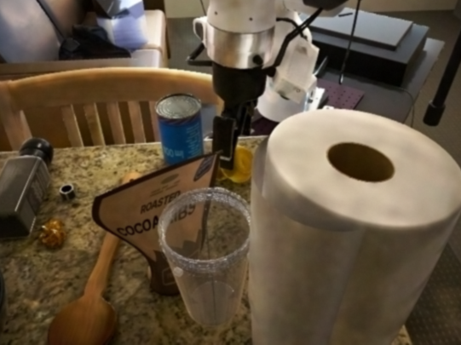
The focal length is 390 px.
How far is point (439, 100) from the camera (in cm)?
121.4
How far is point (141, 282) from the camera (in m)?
0.526
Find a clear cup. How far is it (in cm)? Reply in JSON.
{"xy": [203, 254], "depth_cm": 49.8}
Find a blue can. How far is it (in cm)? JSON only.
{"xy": [175, 129], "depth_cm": 62.9}
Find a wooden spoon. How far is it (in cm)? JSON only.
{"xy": [83, 322], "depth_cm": 47.4}
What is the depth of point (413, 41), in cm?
142.0
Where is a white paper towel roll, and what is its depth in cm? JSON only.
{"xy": [337, 226], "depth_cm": 25.7}
